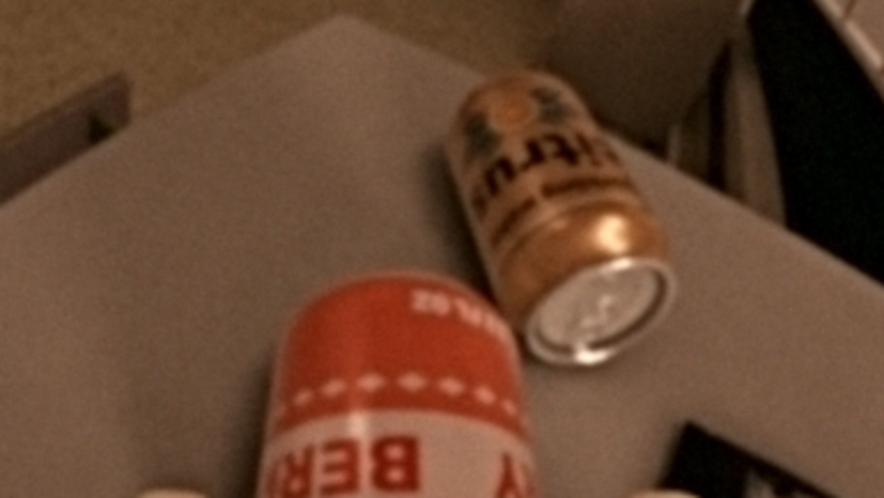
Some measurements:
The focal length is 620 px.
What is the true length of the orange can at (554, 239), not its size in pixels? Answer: 4.7 in
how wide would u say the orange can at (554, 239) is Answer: 2.4 in
